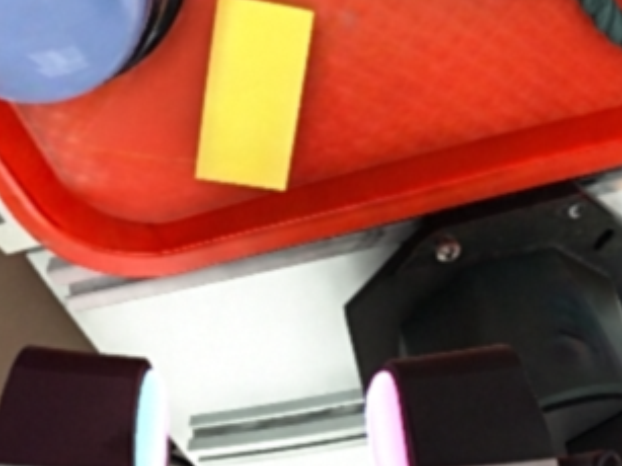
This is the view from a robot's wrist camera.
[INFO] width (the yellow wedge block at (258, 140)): 3.0 cm
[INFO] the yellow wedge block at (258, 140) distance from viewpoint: 18.7 cm
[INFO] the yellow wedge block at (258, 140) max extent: 6.1 cm
